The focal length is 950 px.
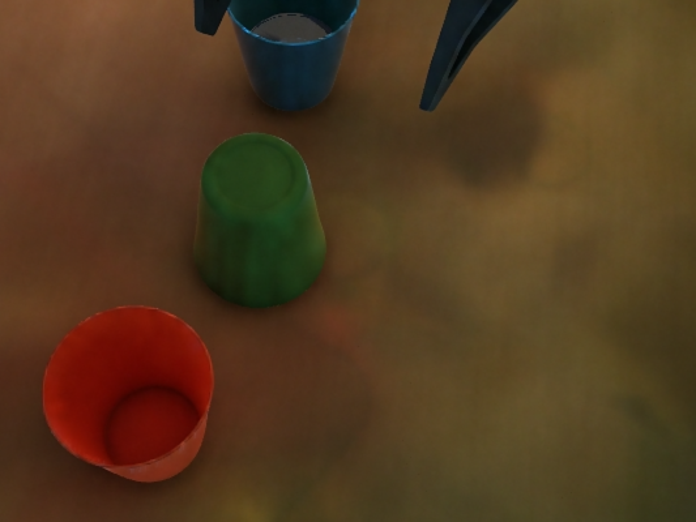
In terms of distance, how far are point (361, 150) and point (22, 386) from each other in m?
0.24

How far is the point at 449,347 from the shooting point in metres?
0.53

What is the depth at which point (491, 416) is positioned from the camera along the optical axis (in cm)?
51.4

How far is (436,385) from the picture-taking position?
52.0cm

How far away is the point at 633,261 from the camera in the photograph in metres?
0.56

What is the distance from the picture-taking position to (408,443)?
50.6 centimetres

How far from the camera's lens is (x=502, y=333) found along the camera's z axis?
53.5 cm

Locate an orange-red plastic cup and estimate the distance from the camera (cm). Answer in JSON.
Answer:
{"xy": [128, 411], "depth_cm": 50.3}

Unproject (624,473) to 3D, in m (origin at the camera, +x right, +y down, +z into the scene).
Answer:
(0.148, 0.113, 0.504)

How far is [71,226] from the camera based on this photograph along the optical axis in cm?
55.1

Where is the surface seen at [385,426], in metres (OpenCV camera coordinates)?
(0.020, 0.089, 0.509)

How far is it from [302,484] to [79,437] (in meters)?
0.12

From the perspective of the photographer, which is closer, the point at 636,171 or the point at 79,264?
the point at 79,264

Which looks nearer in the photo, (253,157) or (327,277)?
(253,157)

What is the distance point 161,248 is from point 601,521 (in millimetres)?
285

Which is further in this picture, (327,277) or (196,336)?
(327,277)

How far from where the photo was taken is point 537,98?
0.61m

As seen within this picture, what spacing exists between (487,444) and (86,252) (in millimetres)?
250

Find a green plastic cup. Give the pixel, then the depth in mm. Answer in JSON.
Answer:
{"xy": [267, 221], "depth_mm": 467}
